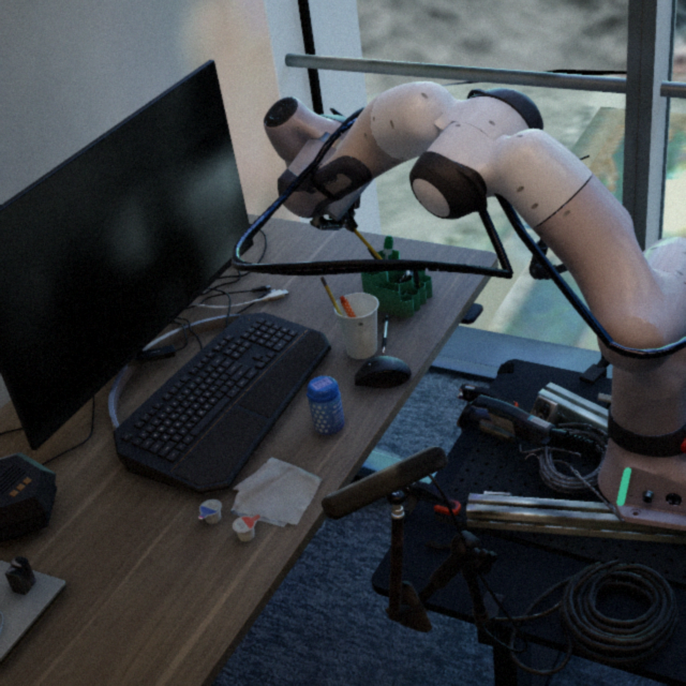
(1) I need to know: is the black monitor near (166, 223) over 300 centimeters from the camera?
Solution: No.
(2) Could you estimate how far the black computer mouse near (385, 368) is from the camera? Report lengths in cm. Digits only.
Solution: 206
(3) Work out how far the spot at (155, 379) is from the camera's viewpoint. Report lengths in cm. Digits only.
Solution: 219
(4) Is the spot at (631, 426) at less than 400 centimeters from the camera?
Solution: Yes.
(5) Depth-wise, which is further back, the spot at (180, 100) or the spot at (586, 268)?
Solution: spot at (180, 100)
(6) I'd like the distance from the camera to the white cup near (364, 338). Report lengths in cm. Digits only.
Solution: 212
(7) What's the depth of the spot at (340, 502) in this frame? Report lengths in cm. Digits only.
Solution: 134
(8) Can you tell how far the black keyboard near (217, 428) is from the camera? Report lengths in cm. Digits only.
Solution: 199
